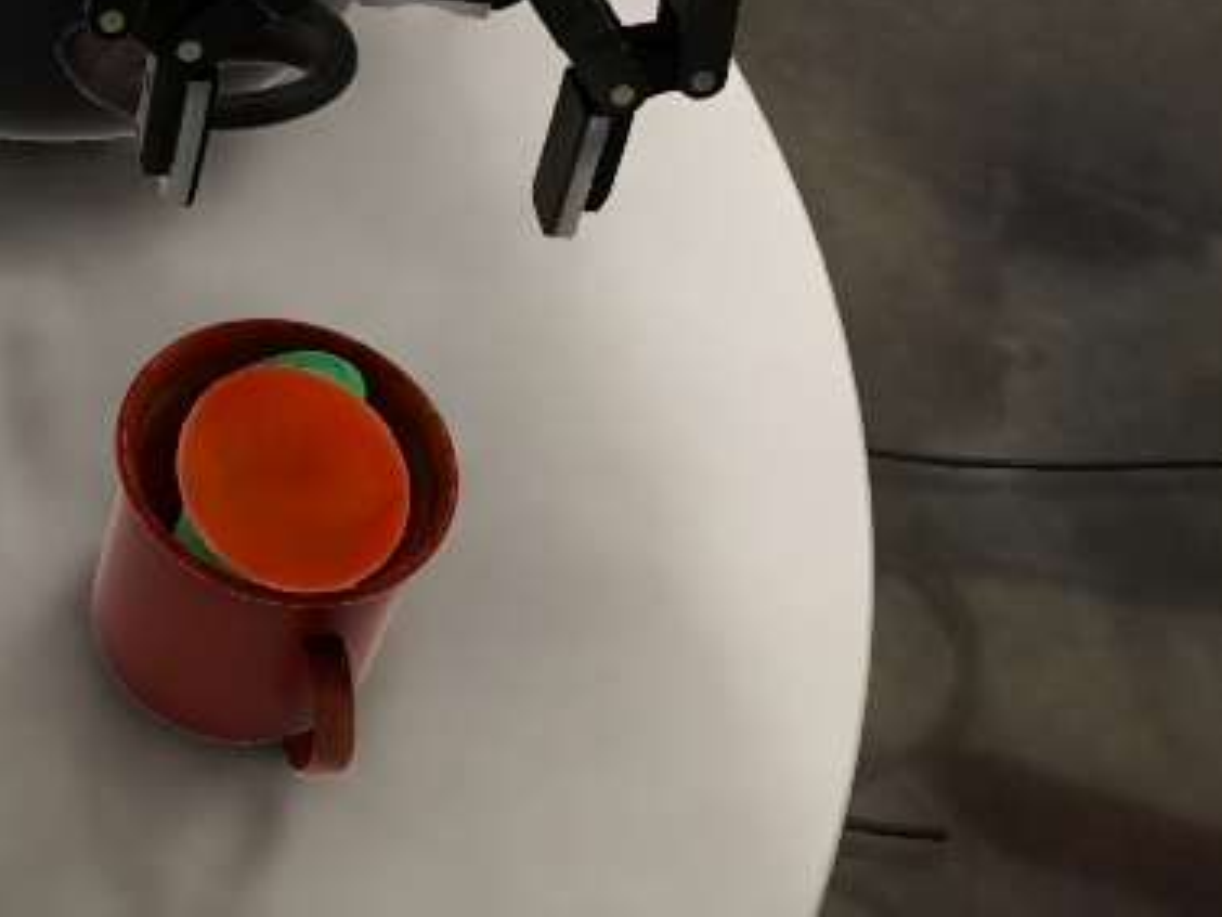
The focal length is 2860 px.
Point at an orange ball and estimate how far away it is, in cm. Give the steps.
Pixel: (284, 469)
Edge pixels: (178, 478), (405, 478)
Size in the image = 405 - 178 = 227 px
True size: about 5.6 cm
Depth = focal length * true size / size in the image = 2860 * 5.6 / 227 = 70.6 cm
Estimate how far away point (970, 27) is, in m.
2.270
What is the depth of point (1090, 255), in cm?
213.5
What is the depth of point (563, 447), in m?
0.882
